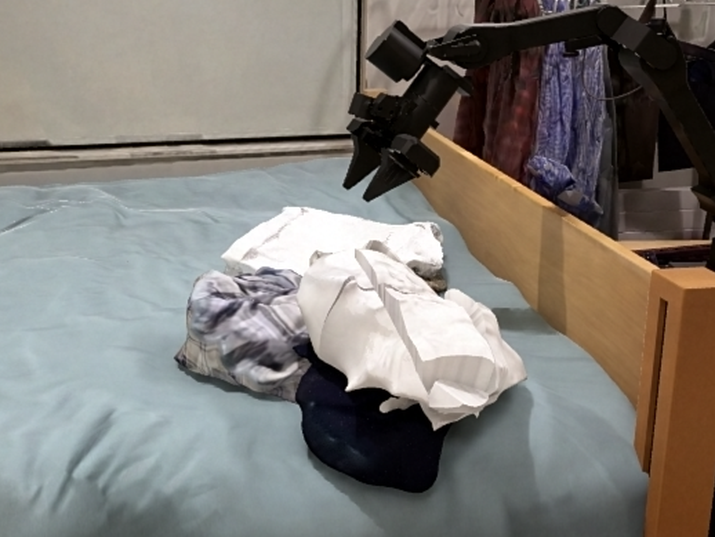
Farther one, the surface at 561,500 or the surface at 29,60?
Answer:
The surface at 29,60
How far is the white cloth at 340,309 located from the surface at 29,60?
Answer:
199.1 cm
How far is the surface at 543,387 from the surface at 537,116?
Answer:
148.2 cm
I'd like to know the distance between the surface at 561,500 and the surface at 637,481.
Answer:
8.9 cm
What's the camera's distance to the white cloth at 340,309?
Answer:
93.4 cm
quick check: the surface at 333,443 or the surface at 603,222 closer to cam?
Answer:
The surface at 333,443
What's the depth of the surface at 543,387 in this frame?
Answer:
105.7 cm
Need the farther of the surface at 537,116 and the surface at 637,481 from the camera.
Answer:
The surface at 537,116
